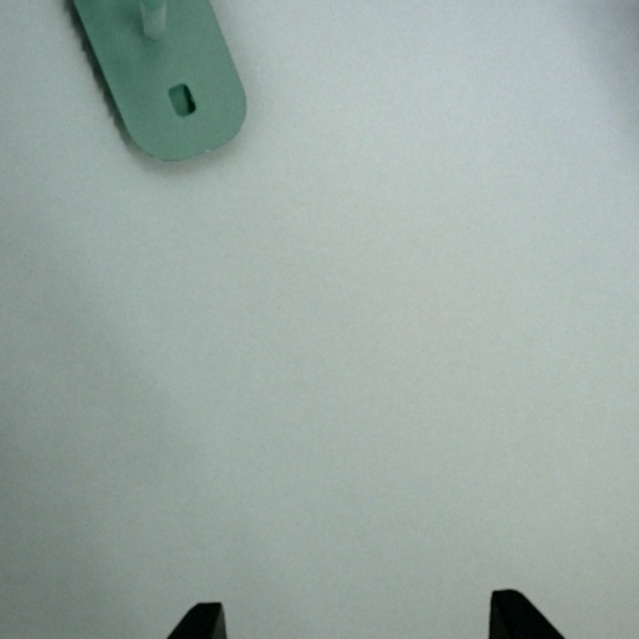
Query: my fingertips and the green hook assembly at x=136, y=47, less than 0.08 m apart?
Result: No.
Query: how far ahead along the gripper direction is the surface at x=123, y=15
(in meters)
Result: Something like 0.110 m.
Query: left or right for the surface at x=241, y=107
Result: Left, as far as I can tell.
Query: Is the surface at x=123, y=15 sitting left or right of the fingertips?
Result: I'd say left.
Query: The surface at x=201, y=137 relative to the end effector axis, up/down, as seen from the wrist camera? (in meters)
Result: 0.024 m up relative to the gripper axis.
Query: Determine the axial distance between the fingertips and the surface at x=241, y=107. (in meters)
Result: Roughly 0.108 m ahead of the tips.
Query: Figure out if the end effector must move up or down in its own image frame to point at the surface at x=241, y=107.
Result: Nudge it up.
Query: So is the surface at x=201, y=137 left of the fingers, or right of them?
Result: Left for the surface at x=201, y=137.
